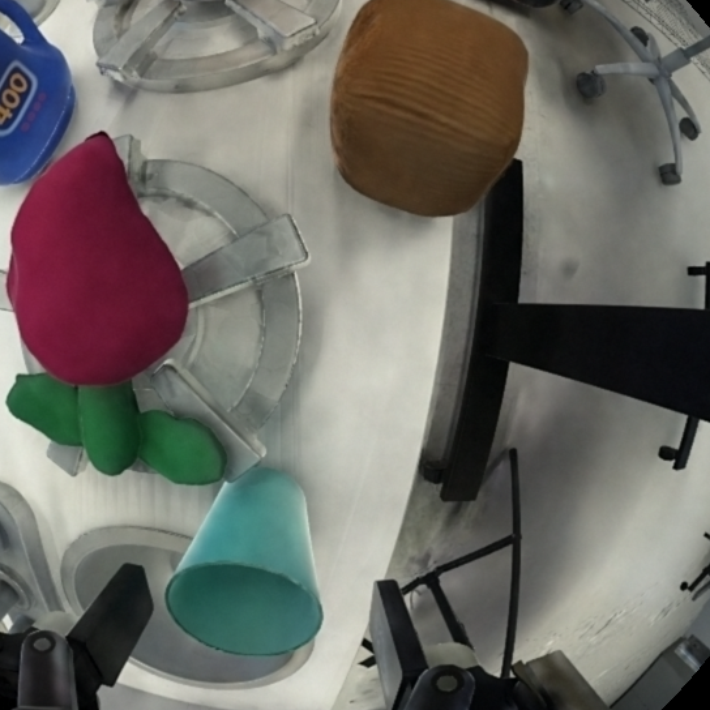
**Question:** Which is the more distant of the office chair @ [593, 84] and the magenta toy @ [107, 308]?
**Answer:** the office chair

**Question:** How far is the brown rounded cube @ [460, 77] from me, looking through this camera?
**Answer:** 2.5 in

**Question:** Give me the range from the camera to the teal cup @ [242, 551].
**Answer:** 3.2 in

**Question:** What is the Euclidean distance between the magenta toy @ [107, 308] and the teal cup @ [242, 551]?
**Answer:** 2.8 in

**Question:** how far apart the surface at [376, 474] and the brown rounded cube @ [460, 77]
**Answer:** 5.8 in

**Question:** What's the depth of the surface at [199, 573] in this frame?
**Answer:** 4.0 in

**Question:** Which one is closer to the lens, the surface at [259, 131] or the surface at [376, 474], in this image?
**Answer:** the surface at [259, 131]

